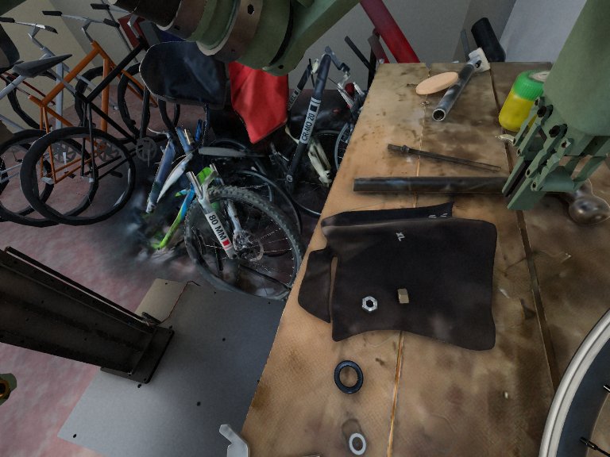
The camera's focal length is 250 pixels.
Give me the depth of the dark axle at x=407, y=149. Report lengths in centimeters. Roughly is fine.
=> 47 cm.
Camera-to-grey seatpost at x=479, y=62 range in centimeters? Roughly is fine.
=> 61 cm.
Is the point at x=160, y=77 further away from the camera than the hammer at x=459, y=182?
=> Yes.
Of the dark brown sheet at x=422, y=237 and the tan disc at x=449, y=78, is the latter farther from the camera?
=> Yes.
